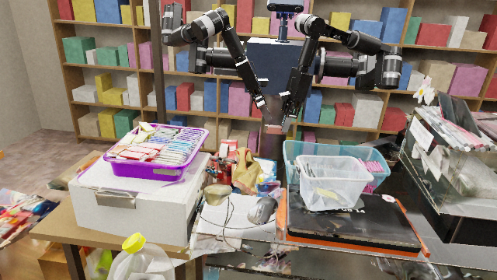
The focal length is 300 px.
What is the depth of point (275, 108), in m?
1.435
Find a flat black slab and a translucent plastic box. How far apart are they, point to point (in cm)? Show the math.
Flat black slab: pixel (387, 230), depth ~ 81.4 cm
Translucent plastic box: pixel (318, 193), depth ~ 83.7 cm
Gap across the image ~ 20.9 cm
Depth gap = 83.7 - 81.4 = 2.3 cm
Straight-line distance = sqrt(gap across the image**2 + depth gap**2) = sqrt(20.9**2 + 2.3**2) = 21.0 cm
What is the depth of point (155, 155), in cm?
88.9
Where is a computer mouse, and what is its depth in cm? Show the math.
Pixel: (265, 212)
Edge pixels: (255, 204), (270, 216)
Apparent span = sqrt((270 - 255)**2 + (216 - 204)**2) = 19 px
Physical span ~ 6.0 cm
Distance from the camera = focal length * physical span / apparent span = 300 * 6.0 / 19 = 94.7 cm
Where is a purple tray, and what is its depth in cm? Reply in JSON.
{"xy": [140, 172], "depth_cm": 87.3}
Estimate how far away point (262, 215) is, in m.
0.882
